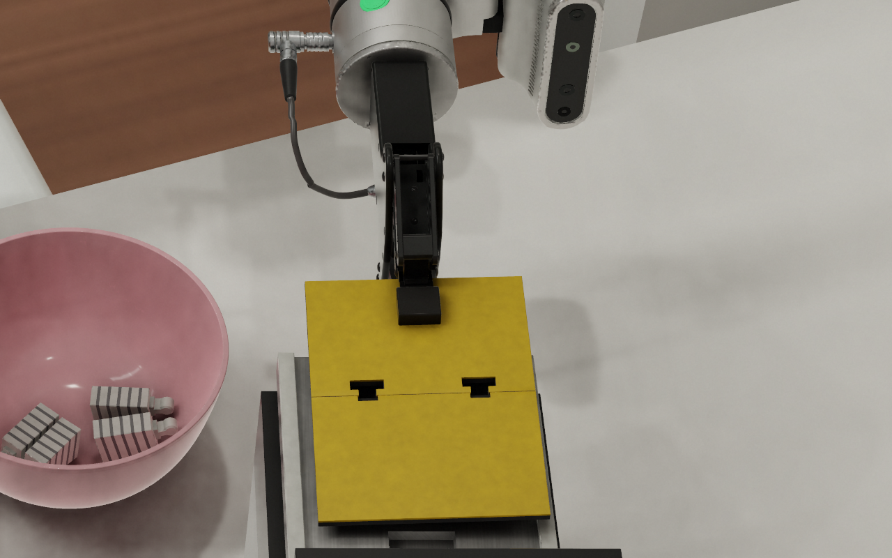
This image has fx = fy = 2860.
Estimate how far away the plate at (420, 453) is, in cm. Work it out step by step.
True span ~ 9.6 cm
Edge pixels: (311, 406), (535, 394)
Span in pixels = sqrt((535 - 311)**2 + (406 - 394)**2) = 224 px
Distance from the camera = focal length * true span / span in pixels = 2860 * 9.6 / 224 = 122.6 cm
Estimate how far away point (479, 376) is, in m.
1.228
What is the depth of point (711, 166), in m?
1.587
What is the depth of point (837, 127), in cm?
161.8
